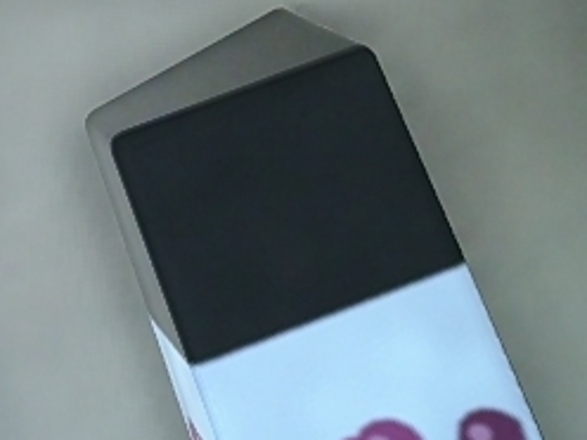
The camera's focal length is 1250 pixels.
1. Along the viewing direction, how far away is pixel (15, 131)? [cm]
22.3 centimetres or so.
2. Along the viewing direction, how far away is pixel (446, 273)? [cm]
18.0 centimetres or so.
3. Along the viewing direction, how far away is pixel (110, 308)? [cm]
22.1 centimetres or so.
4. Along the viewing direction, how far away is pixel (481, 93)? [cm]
23.4 centimetres or so.
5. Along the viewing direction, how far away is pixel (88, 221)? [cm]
22.3 centimetres or so.
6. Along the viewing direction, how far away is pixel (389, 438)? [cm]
17.6 centimetres or so.
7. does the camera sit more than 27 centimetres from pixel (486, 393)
Nope
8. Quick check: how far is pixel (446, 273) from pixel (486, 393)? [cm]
Close to 1.8 centimetres.
